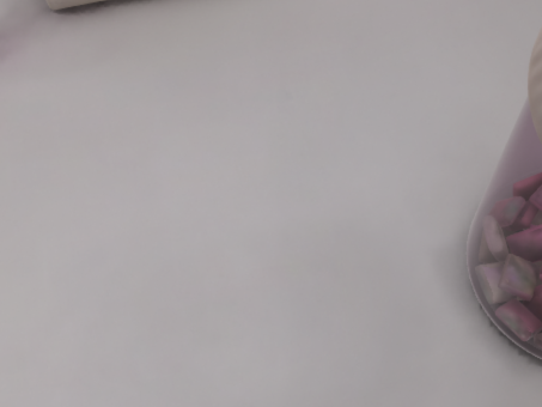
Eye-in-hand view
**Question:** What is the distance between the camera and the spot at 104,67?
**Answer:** Close to 38.7 cm.

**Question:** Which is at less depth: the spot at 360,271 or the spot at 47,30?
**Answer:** That would be the spot at 360,271.

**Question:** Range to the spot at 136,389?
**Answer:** Maybe 31.8 cm.

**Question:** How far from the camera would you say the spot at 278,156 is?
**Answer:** It's about 36.5 cm away.

